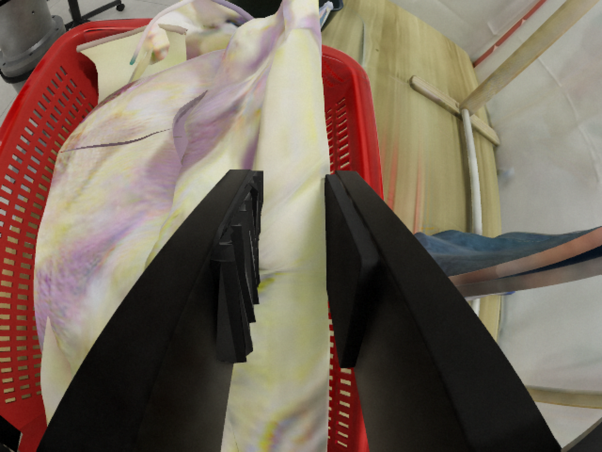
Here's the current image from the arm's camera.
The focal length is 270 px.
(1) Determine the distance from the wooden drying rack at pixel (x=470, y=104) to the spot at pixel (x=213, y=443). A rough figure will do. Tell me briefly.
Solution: It's about 51 cm.
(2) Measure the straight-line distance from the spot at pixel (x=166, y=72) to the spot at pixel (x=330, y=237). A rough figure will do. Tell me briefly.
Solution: About 16 cm apart.
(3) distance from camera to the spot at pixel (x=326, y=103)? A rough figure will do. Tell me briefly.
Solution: Close to 21 cm.
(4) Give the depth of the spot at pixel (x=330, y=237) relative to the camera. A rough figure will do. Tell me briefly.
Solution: Somewhere near 7 cm.
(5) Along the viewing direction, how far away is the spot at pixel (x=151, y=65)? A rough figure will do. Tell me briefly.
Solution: Estimated at 16 cm.
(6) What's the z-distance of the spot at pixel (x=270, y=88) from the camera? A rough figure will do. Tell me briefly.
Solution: About 9 cm from the camera.
